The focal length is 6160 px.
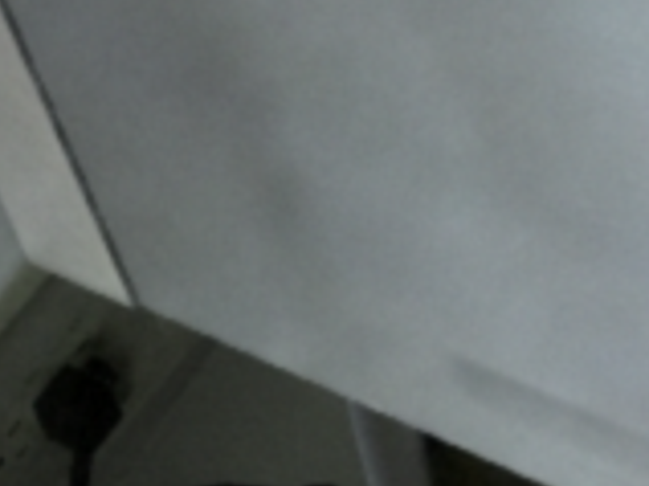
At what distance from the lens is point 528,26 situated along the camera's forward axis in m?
1.358

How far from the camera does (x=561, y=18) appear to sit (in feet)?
4.414

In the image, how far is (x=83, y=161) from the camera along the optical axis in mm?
1560

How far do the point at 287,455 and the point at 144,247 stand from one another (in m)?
0.641

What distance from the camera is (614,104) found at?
1.360 m

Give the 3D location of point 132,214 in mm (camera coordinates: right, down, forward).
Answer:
(-49, -7, 1566)

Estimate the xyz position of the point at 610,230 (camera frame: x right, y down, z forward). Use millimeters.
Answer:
(65, -3, 1408)

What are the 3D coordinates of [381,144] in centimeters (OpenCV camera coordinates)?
(1.3, -2.3, 144.7)

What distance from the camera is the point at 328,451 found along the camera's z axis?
2209mm

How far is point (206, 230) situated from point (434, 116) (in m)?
0.141

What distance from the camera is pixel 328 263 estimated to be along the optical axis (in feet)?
4.972

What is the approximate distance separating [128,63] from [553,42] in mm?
174

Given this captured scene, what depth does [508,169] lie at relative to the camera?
55.76 inches

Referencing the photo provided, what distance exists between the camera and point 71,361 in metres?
2.184

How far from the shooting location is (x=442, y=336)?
1.507 m
